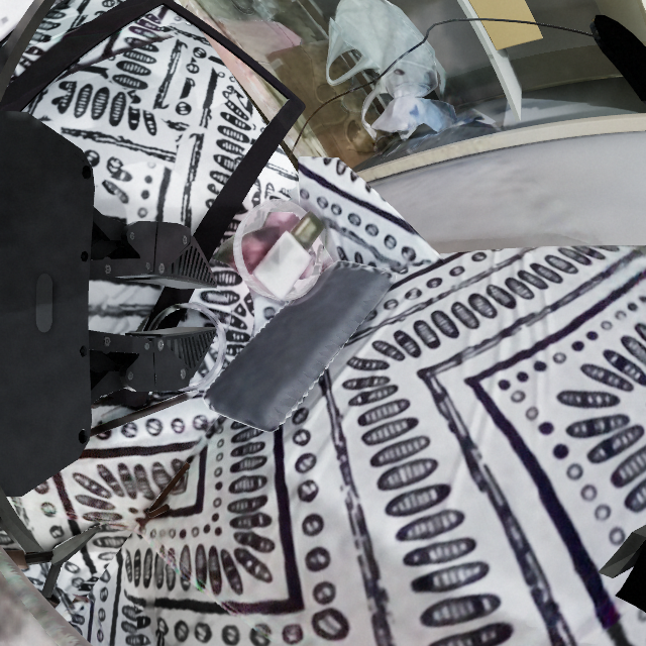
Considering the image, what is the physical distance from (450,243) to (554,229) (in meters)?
0.155

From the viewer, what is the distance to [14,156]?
0.122 feet

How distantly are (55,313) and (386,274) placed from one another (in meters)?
0.246

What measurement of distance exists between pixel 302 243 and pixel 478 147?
2.081 feet

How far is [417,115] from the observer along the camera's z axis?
2.300ft

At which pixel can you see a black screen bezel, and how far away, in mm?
(216, 227), 237 mm

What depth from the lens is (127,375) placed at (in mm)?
107

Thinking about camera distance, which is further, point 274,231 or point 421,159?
point 421,159

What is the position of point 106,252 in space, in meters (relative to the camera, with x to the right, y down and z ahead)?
(-0.081, -0.026, 0.099)

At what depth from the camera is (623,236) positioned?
247 millimetres

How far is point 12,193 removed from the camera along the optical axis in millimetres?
39

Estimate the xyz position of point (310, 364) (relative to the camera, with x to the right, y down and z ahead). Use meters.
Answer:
(-0.009, 0.029, 0.221)

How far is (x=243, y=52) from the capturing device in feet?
0.768

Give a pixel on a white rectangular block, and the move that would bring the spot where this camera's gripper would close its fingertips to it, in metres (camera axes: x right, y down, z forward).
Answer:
[286,272], offset (0.052, -0.033, 0.066)

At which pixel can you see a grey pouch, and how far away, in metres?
[279, 371], 0.225 metres

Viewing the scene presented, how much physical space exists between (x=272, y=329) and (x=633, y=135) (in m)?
0.821

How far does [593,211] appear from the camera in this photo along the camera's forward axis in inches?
12.04

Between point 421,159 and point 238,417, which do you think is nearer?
point 238,417

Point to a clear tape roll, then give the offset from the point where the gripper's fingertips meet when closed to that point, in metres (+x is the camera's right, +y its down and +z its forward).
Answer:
[210, 316], offset (-0.002, 0.005, 0.032)

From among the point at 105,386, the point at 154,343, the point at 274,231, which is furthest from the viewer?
the point at 274,231

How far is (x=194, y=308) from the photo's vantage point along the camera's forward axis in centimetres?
22.2
